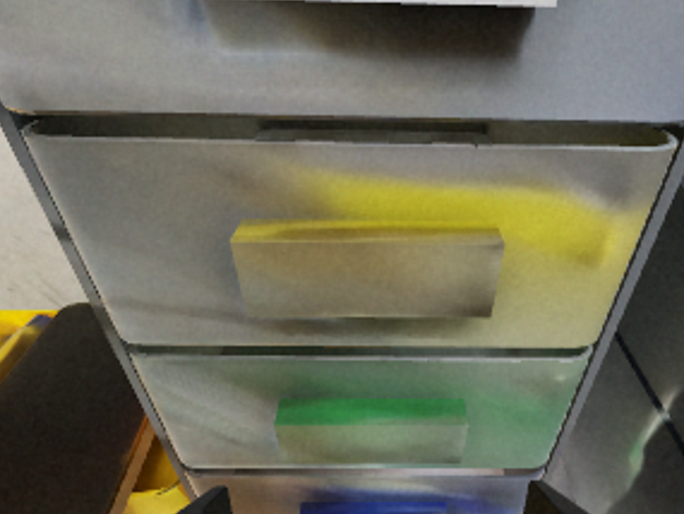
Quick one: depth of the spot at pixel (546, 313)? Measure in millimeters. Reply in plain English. The camera sees the spot at pixel (546, 313) at a depth of 106 mm.
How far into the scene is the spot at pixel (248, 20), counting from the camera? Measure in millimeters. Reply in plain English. Along the camera's viewing axis, the spot at pixel (248, 20) is 84 mm out.
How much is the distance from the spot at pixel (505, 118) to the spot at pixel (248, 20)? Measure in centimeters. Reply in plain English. The 3D distance between the spot at pixel (505, 118) and the spot at pixel (248, 20) comes to 4.5 cm.
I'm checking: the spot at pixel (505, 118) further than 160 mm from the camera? no
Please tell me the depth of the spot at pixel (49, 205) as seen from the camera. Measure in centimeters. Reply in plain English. Seen from the camera, the spot at pixel (49, 205) lies at a depth of 11.4 cm.
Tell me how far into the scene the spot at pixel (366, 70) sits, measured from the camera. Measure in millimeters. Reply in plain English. The distance from the camera to the spot at pixel (366, 70) is 85 mm.
